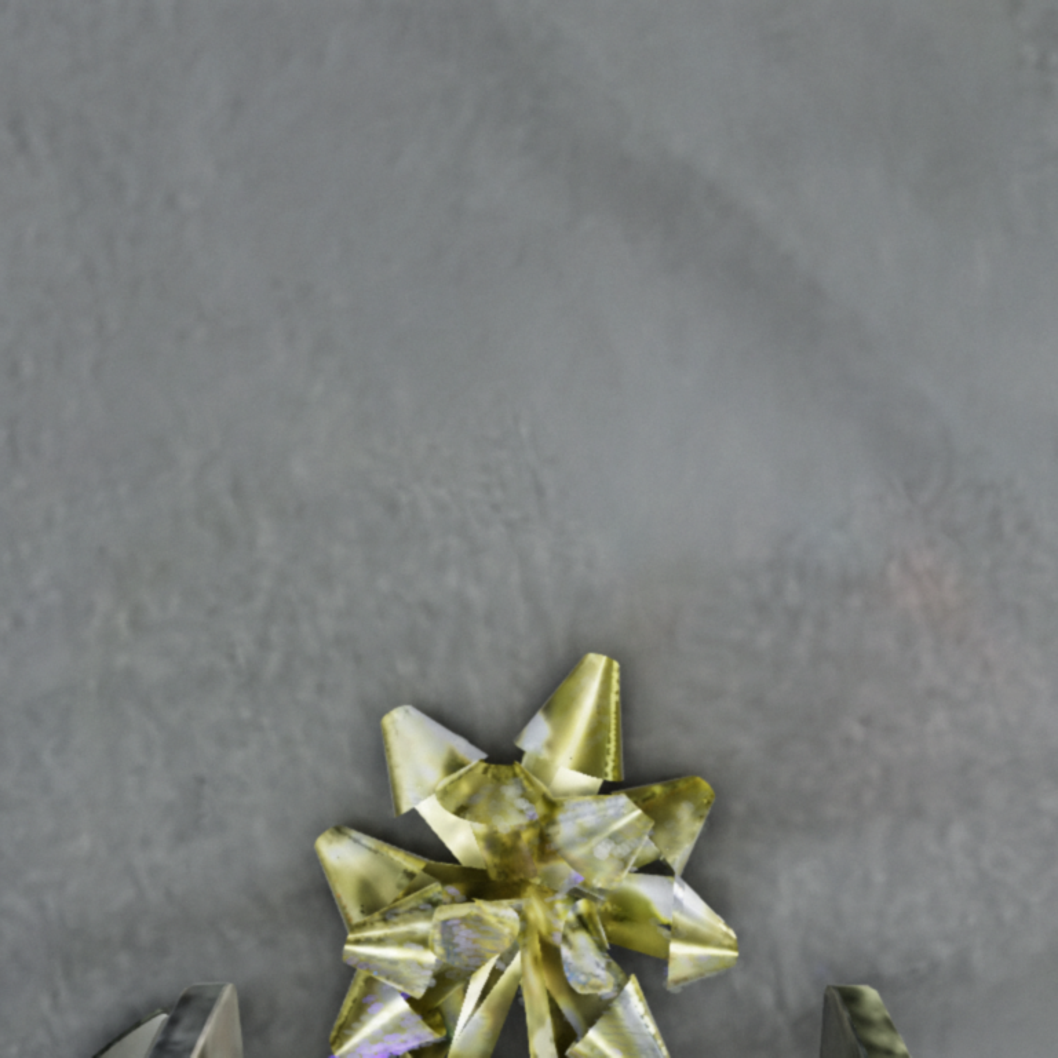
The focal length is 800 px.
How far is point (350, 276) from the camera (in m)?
0.135
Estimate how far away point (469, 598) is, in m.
0.141
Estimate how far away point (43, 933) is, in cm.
14.7
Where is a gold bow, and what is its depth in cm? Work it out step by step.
Location: (568, 898)
Edges: (325, 875), (691, 851)
Apparent size = √((691 - 325)² + (875 - 851)²) = 367 px
Actual size ≈ 6.2 cm
Depth = focal length · actual size / apparent size = 800 · 6.2 / 367 = 13.5 cm
